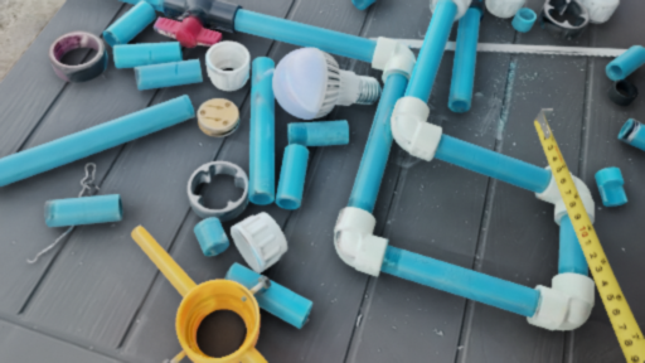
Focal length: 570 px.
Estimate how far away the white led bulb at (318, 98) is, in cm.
49.8
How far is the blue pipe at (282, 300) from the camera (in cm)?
42.2
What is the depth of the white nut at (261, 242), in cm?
41.9
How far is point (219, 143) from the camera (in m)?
0.508
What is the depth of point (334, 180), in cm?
49.8
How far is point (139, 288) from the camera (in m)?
0.435
